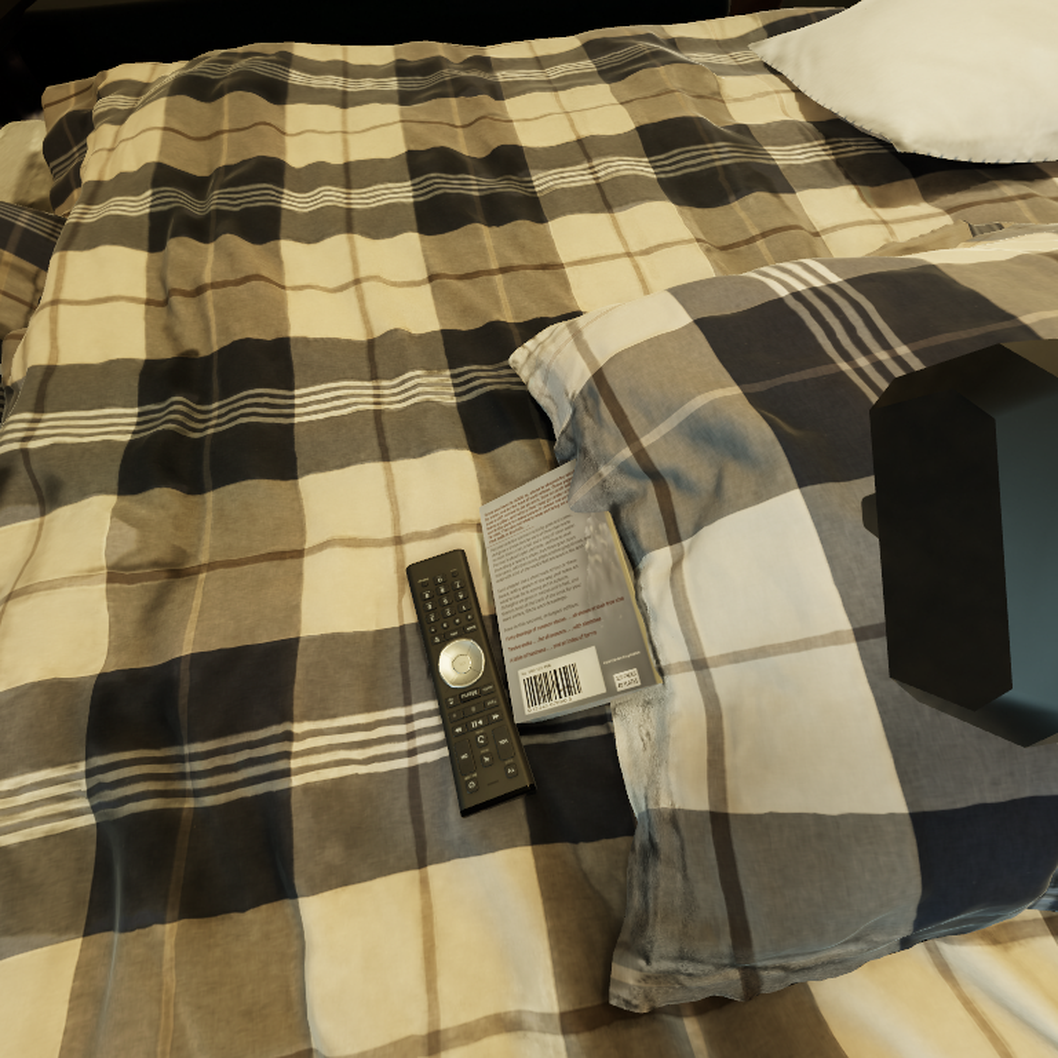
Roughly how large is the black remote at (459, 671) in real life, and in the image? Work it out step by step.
True size ≈ 18.4 cm
Endpoints: (425, 559), (500, 805)
Size in pixels = √((500 - 425)² + (805 - 559)²) = 257 px
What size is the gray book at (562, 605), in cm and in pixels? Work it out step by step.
True size ≈ 17.1 cm
Endpoints: (530, 482), (590, 707)
Size in pixels = √((590 - 530)² + (707 - 482)²) = 233 px
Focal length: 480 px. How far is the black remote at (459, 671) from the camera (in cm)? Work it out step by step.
Distance = focal length · true size / size in pixels = 480 · 18.4 / 257 = 34.4 cm
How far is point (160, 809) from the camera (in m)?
0.30
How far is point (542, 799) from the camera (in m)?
0.32
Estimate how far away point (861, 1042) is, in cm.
25.3
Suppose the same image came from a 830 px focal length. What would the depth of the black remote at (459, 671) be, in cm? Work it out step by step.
Distance = focal length · true size / size in pixels = 830 · 18.4 / 257 = 59.4 cm
